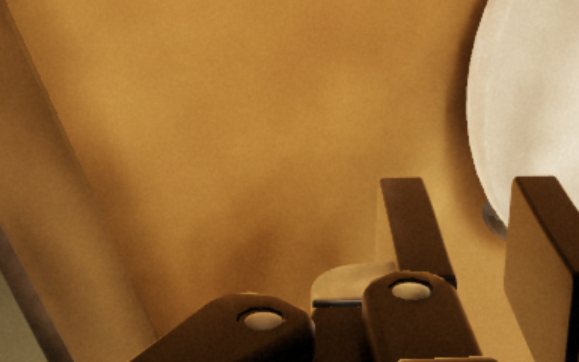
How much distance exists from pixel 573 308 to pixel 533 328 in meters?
0.02

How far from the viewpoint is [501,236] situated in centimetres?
30.0

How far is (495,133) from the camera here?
0.889ft

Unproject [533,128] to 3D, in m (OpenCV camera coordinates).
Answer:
(0.068, -0.015, 0.287)

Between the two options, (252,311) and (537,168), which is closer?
(252,311)

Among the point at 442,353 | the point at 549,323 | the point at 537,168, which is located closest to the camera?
the point at 442,353

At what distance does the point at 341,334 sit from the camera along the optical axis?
126mm

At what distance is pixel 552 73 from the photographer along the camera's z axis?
28.6 cm

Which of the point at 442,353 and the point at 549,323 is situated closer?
the point at 442,353

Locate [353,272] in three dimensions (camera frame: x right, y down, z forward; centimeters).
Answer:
(0.9, 1.2, 14.0)

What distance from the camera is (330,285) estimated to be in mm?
136

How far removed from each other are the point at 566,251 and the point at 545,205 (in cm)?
1.5

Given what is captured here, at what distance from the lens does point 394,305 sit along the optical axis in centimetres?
11.9

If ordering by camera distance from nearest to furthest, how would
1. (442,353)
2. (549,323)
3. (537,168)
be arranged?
(442,353) < (549,323) < (537,168)

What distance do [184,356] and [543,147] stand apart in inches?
7.99

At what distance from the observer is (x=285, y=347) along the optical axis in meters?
0.11

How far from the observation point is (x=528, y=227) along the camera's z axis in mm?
155

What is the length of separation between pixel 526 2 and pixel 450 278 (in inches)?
5.93

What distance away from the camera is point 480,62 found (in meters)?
0.24

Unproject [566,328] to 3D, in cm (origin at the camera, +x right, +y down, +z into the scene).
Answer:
(3.7, 1.9, 13.6)

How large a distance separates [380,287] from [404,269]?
0.01 m

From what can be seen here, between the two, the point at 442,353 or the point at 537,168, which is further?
the point at 537,168
